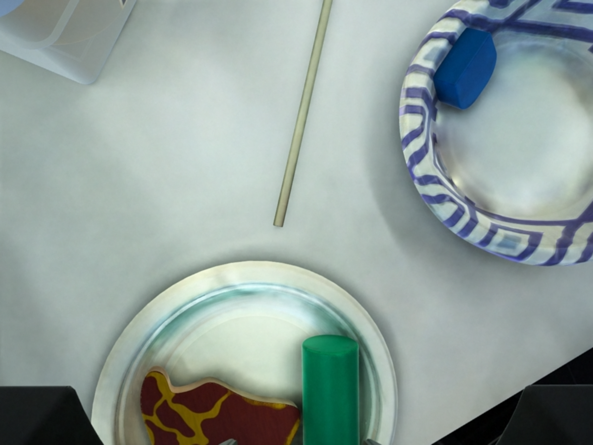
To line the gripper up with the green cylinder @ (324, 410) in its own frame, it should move 1.2 cm to the right and 2.1 cm down.
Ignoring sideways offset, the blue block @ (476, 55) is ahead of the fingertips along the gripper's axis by 10.8 cm.
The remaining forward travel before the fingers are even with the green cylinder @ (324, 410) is 3.8 cm.
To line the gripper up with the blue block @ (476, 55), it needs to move 8.9 cm to the right.
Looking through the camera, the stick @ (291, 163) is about 21.3 cm away.
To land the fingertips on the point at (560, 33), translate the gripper 14.4 cm to the right, 15.1 cm up and 13.4 cm forward.
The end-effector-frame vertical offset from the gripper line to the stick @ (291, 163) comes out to 8.4 cm up.
